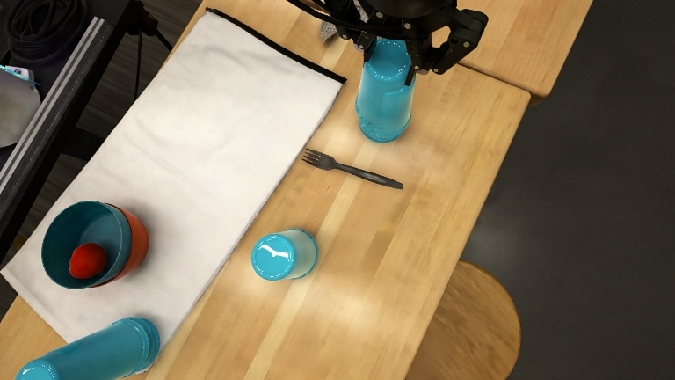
Not the pixel distance, the real one: how far is the white towel @ (206, 105) from the black fork @ (329, 165)? Answer: 24.1 cm
Not the pixel distance, the real one: how far is the spot at pixel (558, 358) from the blue cup @ (386, 69)? Answer: 157.2 cm
Not the pixel distance, the real one: how far is the spot at pixel (106, 113) from the spot at pixel (394, 156)? Answer: 189.2 cm
Not the pixel distance, the real one: how far is the spot at pixel (557, 92) from the spot at pixel (548, 135)? Answer: 22.4 cm
Not the pixel distance, the real one: how far is the spot at pixel (395, 55) from the spot at pixel (661, 175)? Answer: 176.3 cm
Is the white towel @ (206, 105) less than 30 cm from the camera? True or false? Answer: false
